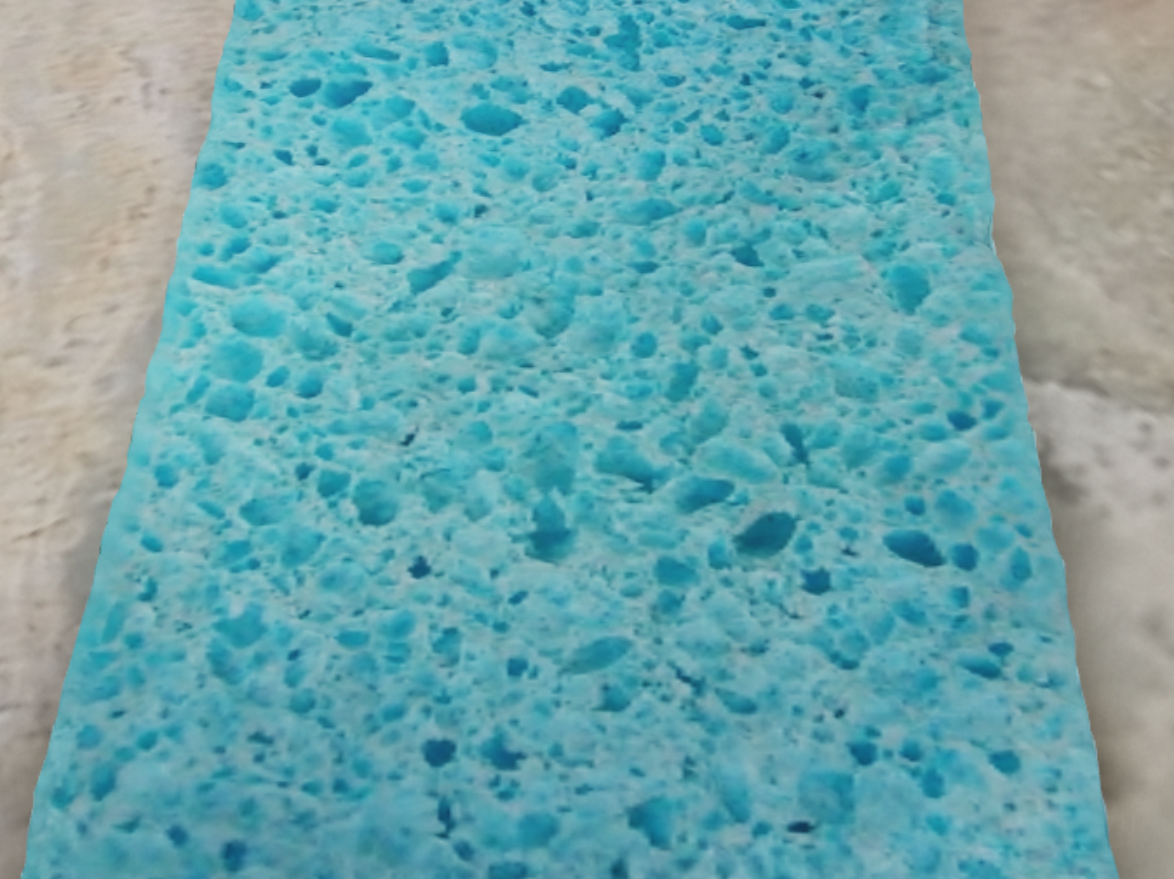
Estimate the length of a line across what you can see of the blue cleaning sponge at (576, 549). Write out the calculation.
True size ~ 7.5 cm
Edge pixels: (99, 549), (1057, 549)
Apparent size = 1057 - 99 = 958 px
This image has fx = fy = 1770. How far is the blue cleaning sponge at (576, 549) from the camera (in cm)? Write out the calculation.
Distance from the camera = focal length * true size / apparent size = 1770 * 7.5 / 958 = 13.9 cm
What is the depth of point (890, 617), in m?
0.13
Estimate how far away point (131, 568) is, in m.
0.14
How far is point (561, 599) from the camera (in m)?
0.14
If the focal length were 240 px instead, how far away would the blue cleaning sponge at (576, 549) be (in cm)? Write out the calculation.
Distance from the camera = focal length * true size / apparent size = 240 * 7.5 / 958 = 1.9 cm
